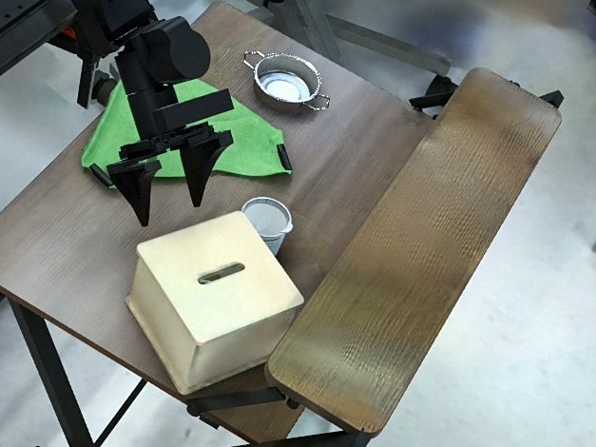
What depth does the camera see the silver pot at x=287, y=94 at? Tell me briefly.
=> I'd say 179 cm.
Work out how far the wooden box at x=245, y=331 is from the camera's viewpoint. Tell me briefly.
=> About 140 cm from the camera.
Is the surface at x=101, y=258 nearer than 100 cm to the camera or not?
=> No
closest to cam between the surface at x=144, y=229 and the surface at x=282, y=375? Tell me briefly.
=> The surface at x=282, y=375 is nearer the lens.
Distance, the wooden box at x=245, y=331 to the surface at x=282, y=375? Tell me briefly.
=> 9 cm
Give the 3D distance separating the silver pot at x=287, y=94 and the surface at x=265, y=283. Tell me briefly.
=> Around 45 cm, point to point.
